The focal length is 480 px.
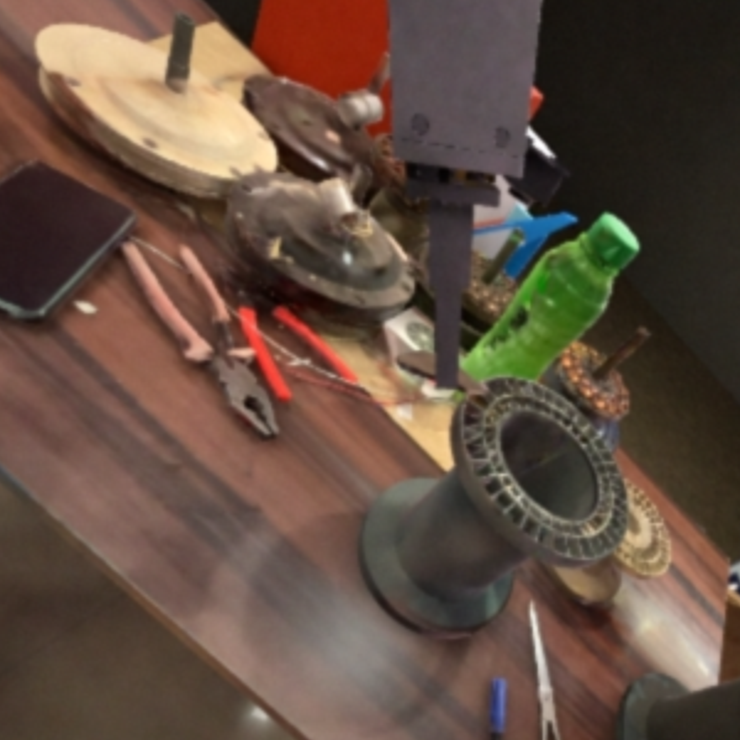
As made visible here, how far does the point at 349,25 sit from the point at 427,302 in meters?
0.429

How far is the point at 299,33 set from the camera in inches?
34.63

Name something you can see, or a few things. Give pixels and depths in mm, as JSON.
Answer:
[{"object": "large grey flanged cylinder", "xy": [546, 494], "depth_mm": 373}, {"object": "cream fan motor", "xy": [203, 146], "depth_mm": 609}, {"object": "black phone", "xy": [3, 255], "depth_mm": 485}, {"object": "dark brown fan motor", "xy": [331, 250], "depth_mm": 553}]

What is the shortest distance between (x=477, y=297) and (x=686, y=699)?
19.82 inches

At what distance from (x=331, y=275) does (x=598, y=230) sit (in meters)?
0.263

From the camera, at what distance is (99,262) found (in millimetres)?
526

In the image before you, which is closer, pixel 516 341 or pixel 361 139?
pixel 516 341

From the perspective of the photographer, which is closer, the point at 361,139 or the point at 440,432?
the point at 440,432

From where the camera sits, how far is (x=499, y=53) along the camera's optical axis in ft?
0.530

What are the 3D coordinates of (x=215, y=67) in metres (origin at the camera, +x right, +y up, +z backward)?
(-0.148, 0.366, -0.845)

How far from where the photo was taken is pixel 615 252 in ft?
1.367

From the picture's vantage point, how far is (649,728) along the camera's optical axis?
337 mm

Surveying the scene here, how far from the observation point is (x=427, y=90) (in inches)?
6.66

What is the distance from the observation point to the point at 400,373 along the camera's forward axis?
579mm

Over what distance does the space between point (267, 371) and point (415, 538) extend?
0.211 meters

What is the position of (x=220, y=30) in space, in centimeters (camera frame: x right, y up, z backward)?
(-15.2, 44.8, -92.5)

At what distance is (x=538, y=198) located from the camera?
0.776 feet
